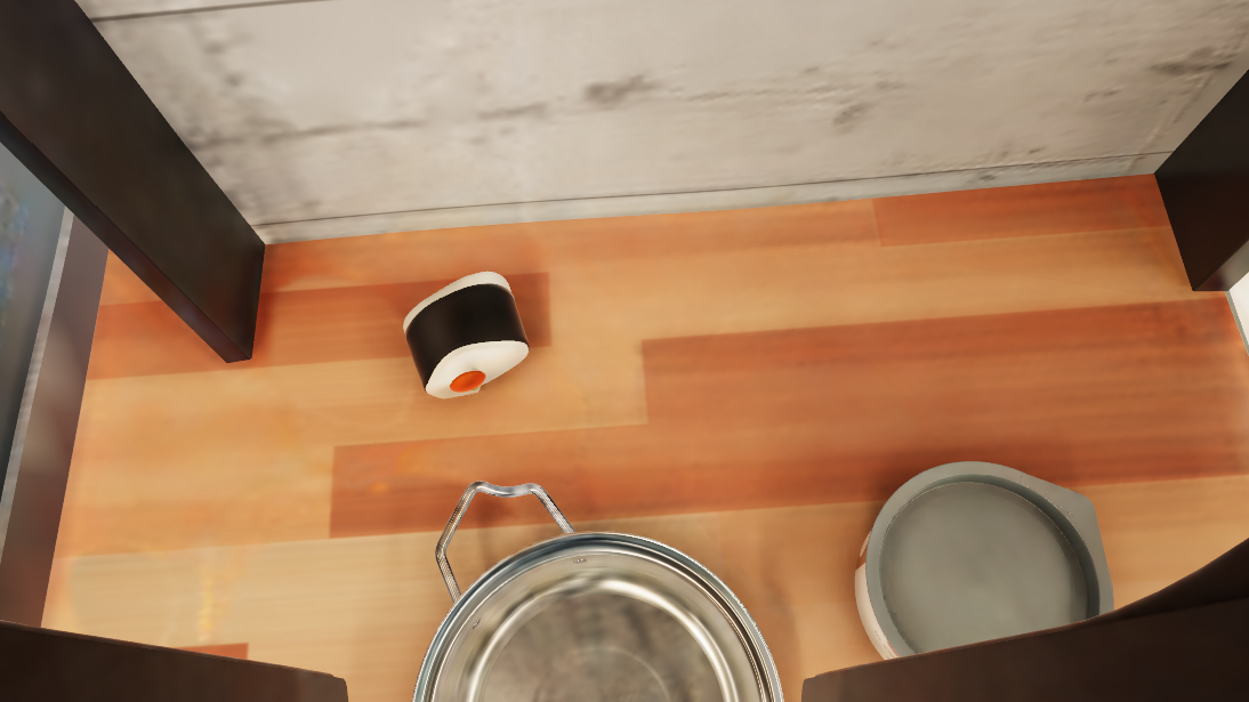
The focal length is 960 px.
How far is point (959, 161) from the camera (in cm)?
32.3
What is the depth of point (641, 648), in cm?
28.4
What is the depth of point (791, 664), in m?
0.281
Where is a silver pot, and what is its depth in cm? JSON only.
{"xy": [625, 642], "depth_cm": 28.5}
